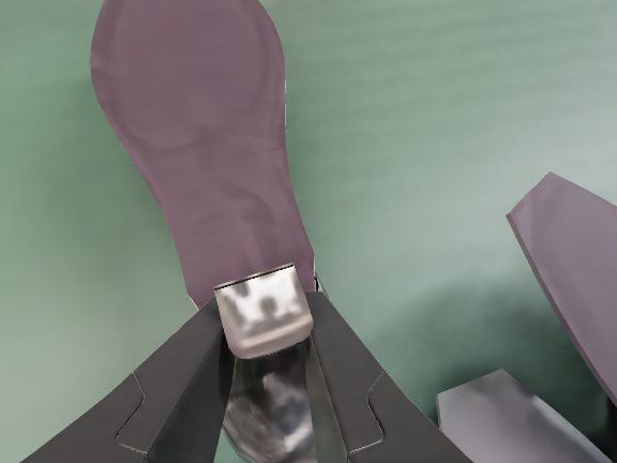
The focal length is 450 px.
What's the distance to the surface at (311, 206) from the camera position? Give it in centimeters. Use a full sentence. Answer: In this image, the depth of the surface at (311, 206) is roughly 22.5 cm.
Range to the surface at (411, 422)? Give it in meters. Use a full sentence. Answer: Measured from the camera, the surface at (411, 422) is 0.064 m away.
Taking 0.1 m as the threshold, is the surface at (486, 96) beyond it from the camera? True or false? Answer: true
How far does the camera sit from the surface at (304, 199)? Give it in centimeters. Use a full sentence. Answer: The distance between the lens and the surface at (304, 199) is 22.7 cm.
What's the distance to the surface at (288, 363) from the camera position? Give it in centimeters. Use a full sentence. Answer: From the viewpoint of this photo, the surface at (288, 363) is 10.5 cm away.
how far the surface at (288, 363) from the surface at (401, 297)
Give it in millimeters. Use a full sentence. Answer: The distance from the surface at (288, 363) to the surface at (401, 297) is 113 mm.
